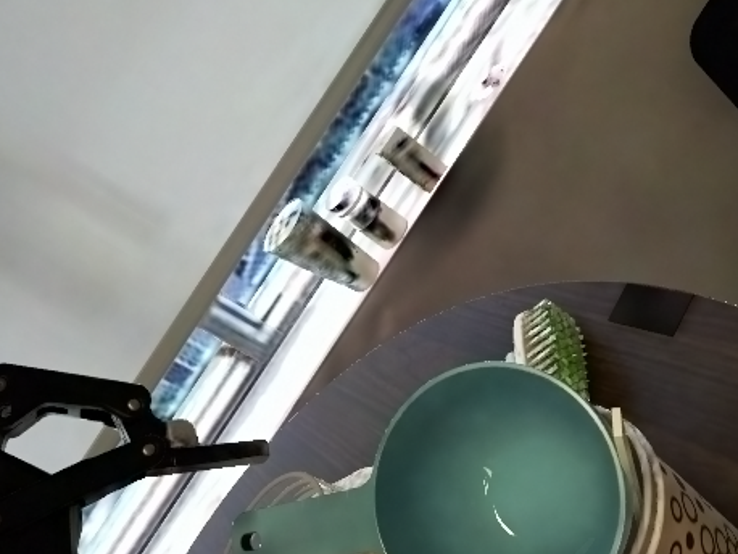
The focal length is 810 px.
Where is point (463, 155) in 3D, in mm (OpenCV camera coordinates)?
(139, -178, 1185)

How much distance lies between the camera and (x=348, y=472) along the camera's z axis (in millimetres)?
627

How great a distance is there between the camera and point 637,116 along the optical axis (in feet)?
4.232

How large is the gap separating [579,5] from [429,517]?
105.2cm

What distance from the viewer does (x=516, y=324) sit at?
51.4 cm

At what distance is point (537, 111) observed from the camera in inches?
47.88

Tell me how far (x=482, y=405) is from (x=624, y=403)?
0.545ft

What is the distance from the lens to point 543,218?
126.8 centimetres

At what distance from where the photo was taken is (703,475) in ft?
1.295

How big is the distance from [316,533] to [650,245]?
1.179 meters

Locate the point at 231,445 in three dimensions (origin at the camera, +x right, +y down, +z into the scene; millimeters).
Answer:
(-53, 66, 318)

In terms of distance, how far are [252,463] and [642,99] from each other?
44.37 inches

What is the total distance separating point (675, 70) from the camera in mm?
1297

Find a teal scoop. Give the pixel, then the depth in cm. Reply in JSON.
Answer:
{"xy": [458, 467], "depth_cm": 33.1}

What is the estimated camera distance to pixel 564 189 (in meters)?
1.270
